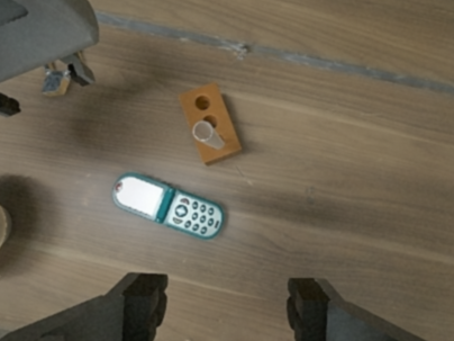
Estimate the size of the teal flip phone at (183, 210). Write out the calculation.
Actual size ~ 15.9 cm
Edge pixels: (113, 185), (222, 225)
Size in the image = sqrt((222 - 113)**2 + (225 - 185)**2) = 116 px
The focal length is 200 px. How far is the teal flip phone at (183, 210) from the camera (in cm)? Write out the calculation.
Distance from the camera = focal length * actual size / size in the image = 200 * 15.9 / 116 = 27.4 cm
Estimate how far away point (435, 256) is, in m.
0.30
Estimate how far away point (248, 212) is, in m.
0.29
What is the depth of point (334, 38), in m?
0.32
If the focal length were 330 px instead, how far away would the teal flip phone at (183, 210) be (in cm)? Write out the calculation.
Distance from the camera = focal length * actual size / size in the image = 330 * 15.9 / 116 = 45.2 cm
